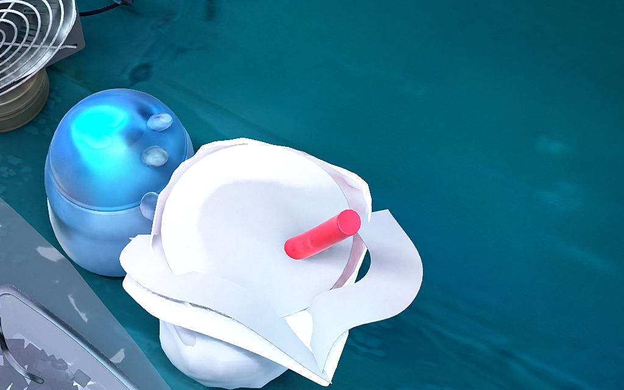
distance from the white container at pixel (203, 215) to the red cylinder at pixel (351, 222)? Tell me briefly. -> Around 96mm.
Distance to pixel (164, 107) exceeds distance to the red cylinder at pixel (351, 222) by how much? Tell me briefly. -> By about 126mm.
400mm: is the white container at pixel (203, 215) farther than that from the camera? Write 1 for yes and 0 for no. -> 1
